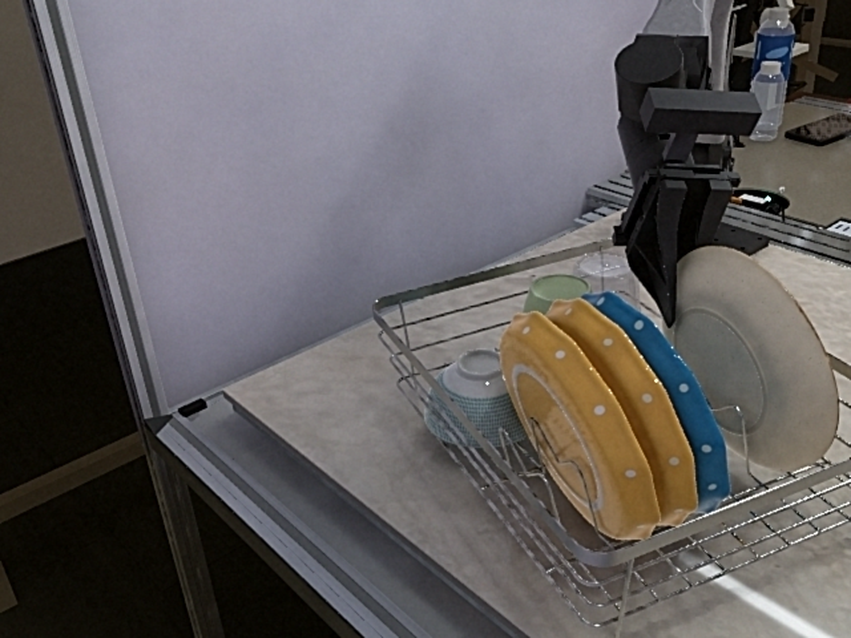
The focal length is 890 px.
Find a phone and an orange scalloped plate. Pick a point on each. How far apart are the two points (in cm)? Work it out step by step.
Phone: pixel (821, 137), depth ≈ 149.9 cm
Orange scalloped plate: pixel (616, 481), depth ≈ 61.0 cm
Difference across the image ≈ 67.6 cm
Depth difference = 149.9 - 61.0 = 88.9 cm
Distance = √(difference across the image² + depth difference²) = √(67.6² + 88.9²) = 111.7 cm
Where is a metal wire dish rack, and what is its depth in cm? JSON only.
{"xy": [793, 488], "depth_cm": 61.0}
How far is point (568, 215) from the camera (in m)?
1.406
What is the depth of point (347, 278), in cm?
115.3
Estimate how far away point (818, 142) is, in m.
1.490
